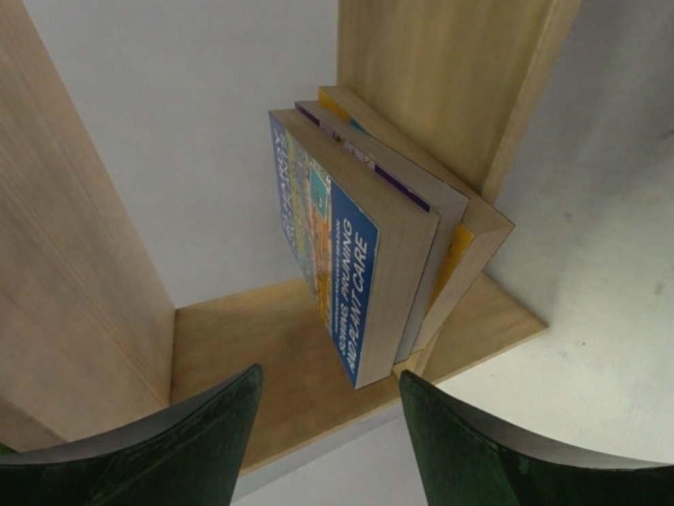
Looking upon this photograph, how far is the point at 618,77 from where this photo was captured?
23.0 centimetres

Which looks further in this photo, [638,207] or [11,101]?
[638,207]

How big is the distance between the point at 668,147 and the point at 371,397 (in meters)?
0.318

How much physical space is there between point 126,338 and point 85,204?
0.096 m

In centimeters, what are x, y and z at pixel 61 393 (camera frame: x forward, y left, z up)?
(12.4, 12.7, -6.5)

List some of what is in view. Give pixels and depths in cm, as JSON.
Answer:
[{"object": "purple book", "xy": [435, 189], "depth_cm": 11.9}, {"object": "blue book", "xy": [339, 202], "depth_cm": 12.9}]

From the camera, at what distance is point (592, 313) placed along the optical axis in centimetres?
28.5

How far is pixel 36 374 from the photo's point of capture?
113 millimetres

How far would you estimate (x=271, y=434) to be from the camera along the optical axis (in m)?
0.230

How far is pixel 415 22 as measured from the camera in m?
0.152

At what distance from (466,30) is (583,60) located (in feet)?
0.719

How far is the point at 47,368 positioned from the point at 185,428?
10.7 cm

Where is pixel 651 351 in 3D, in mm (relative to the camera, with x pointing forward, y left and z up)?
(248, -286, -90)

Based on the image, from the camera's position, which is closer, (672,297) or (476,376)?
(672,297)

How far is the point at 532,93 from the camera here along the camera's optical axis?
0.112 m

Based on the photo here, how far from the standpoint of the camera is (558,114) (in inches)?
10.83

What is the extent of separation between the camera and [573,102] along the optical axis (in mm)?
262

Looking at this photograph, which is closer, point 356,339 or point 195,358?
point 356,339
